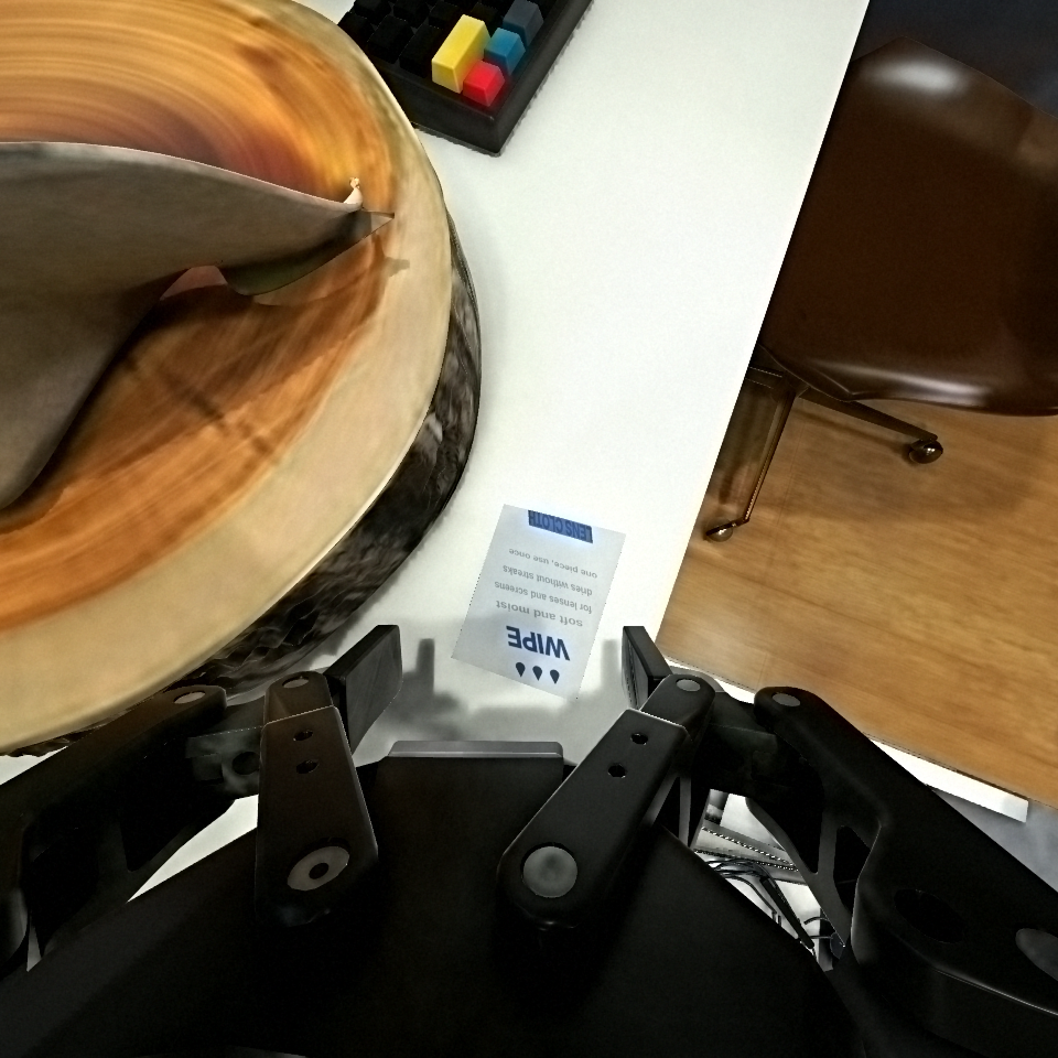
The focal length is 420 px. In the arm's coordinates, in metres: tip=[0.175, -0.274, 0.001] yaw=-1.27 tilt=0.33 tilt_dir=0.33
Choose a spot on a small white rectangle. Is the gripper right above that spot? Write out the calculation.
Small white rectangle: at (551, 590)
Where the gripper would land: (523, 636)
Offset right in the picture ~ 0.012 m
Offset up in the picture ~ 0.020 m
Picture right, in the arm's axes = (cos(yaw), sin(yaw)) = (cos(-1.27), sin(-1.27)) = (0.296, -0.955)
Picture up, in the arm's axes = (-sin(yaw), cos(yaw)) = (0.955, 0.296)
Move = offset right * picture right + offset up * picture up = 0.012 * (0.296, -0.955) + 0.020 * (0.955, 0.296) = (0.023, -0.006) m
Target = tip + move = (0.175, -0.274) + (0.023, -0.006) = (0.198, -0.280) m
Distance to move = sqrt(0.023**2 + (-0.006)**2) = 0.024 m
Lined up (within 0.02 m)? 0.024 >= 0.02, so no
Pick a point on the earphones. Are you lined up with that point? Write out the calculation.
Earphones: at (837, 948)
Where the gripper would land: (523, 636)
Offset right in the picture ~ 0.200 m
Offset up in the picture ~ -0.209 m
Picture right, in the arm's axes = (cos(yaw), sin(yaw)) = (cos(-1.27), sin(-1.27)) = (0.296, -0.955)
Picture up, in the arm's axes = (-sin(yaw), cos(yaw)) = (0.955, 0.296)
Move = offset right * picture right + offset up * picture up = 0.200 * (0.296, -0.955) + (-0.209) * (0.955, 0.296) = (-0.140, -0.253) m
Target = tip + move = (0.175, -0.274) + (-0.140, -0.253) = (0.035, -0.527) m
Distance to move = sqrt((-0.140)**2 + (-0.253)**2) = 0.289 m
Lined up (within 0.02 m)? 0.289 >= 0.02, so no
